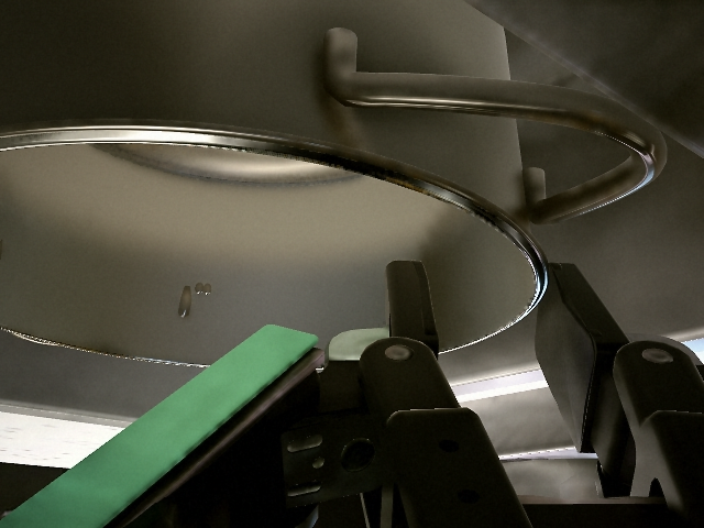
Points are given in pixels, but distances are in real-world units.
est. distance point (293, 10) to point (465, 73)	3.2 centimetres.
camera-to-point (461, 448) distance	9.4 centimetres.
point (84, 242) depth beyond point (400, 275)	5.3 centimetres.
camera-to-point (465, 73) distance	13.1 centimetres.
